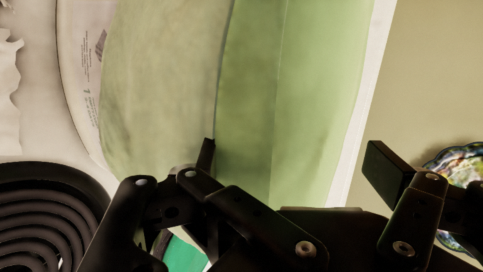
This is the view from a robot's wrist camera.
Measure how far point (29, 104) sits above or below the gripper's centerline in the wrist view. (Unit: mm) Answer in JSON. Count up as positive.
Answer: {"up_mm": 3}
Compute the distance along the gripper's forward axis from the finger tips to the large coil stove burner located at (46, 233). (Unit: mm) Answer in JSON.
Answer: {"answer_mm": 50}
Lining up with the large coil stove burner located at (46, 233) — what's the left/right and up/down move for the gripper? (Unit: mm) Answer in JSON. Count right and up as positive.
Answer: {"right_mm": -213, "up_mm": -117}
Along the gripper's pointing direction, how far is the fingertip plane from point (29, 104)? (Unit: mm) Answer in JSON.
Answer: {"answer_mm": 73}
